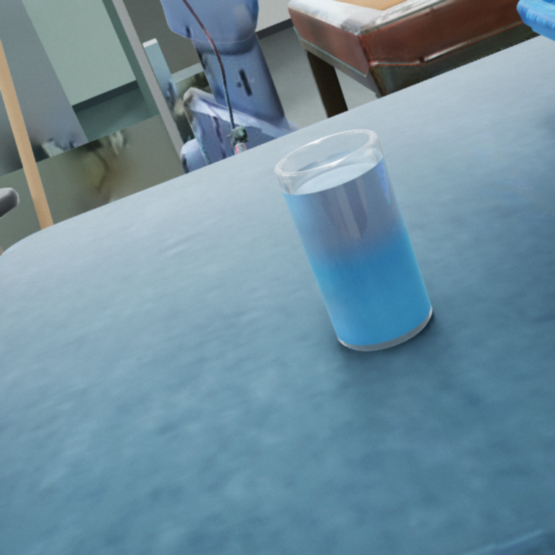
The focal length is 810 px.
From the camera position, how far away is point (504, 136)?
0.650 metres

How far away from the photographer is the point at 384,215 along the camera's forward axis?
0.396 meters

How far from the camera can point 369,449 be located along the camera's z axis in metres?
0.351

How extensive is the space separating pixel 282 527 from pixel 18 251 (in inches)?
25.02

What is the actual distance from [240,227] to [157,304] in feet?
0.405

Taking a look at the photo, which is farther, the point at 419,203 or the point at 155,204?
the point at 155,204

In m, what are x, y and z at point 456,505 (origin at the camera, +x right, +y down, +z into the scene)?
(0.067, 0.086, 0.303)

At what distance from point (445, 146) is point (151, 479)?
16.15 inches

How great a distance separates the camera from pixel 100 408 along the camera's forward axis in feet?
1.564

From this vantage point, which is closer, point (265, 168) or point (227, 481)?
point (227, 481)

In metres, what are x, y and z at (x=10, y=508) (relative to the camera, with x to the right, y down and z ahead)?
(-0.137, 0.119, 0.414)

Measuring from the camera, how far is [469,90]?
80.8cm

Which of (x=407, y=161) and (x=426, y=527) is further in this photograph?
(x=407, y=161)

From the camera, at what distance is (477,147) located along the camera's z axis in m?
0.648

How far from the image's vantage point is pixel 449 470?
0.321 metres

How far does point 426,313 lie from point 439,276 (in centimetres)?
5.5

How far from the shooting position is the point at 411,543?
294 mm

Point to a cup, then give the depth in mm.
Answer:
(340, 220), 390 mm
